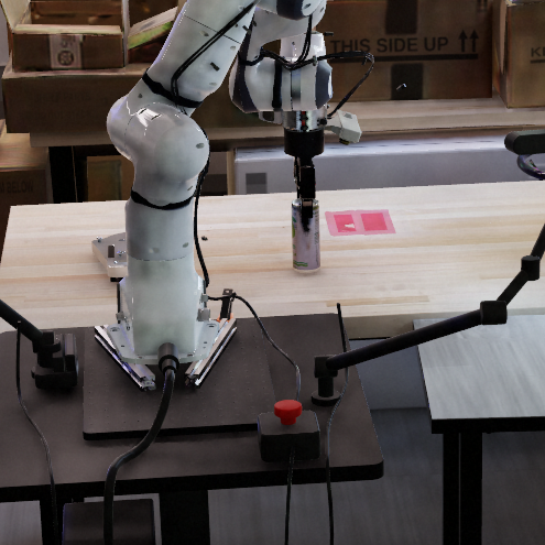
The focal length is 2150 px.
[request] the depth at the surface at <536, 409> in metres?
[reply] 3.46 metres.
[request] I'm checking: the box at <143, 35> further than 3 metres from the camera?
[reply] Yes.
[request] Depth of the red sheet at <333, 222> from the viewer in metres?
[reply] 4.34 metres.
[request] closer one? the surface at <436, 37> / the surface at <149, 312>
[reply] The surface at <149, 312>.
[request] How much distance separates the camera from the surface at <521, 440> in metres?
[reply] 5.10 metres.
